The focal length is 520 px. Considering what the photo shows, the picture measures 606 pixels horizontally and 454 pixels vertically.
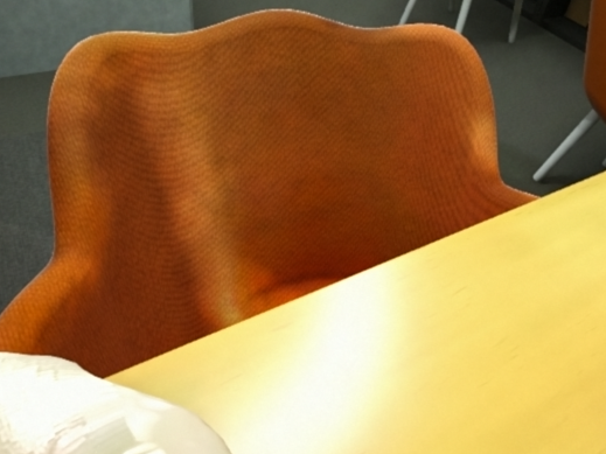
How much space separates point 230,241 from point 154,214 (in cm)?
10.2

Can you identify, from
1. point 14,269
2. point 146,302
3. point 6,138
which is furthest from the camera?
point 6,138

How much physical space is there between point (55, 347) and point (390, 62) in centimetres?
45.2

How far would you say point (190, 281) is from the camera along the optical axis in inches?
25.51

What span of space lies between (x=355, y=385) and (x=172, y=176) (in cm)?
34.0

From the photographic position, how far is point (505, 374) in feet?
1.158

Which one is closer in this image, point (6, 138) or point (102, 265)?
point (102, 265)

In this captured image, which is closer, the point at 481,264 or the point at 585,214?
the point at 481,264

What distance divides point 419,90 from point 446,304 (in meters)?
0.321

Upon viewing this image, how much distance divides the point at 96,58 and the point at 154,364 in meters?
0.296

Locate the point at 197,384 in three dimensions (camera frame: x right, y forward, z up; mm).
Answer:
(-62, 337, -94)

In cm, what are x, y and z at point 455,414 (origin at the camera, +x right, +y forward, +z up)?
(9.7, 33.2, -11.7)

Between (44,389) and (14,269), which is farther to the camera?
(14,269)

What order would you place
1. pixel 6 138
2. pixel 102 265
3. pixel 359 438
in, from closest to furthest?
pixel 359 438 → pixel 102 265 → pixel 6 138

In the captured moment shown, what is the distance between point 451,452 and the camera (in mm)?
317

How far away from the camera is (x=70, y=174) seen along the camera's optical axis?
486mm

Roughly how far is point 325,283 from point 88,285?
1.008ft

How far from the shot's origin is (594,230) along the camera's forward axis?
45.6 cm

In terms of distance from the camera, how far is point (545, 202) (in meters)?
0.478

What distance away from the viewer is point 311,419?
326 mm

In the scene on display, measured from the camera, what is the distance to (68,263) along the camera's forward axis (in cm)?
49.0

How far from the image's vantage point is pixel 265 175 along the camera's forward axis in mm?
629

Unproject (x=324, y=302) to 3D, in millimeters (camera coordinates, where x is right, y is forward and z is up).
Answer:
(17, 383, -53)
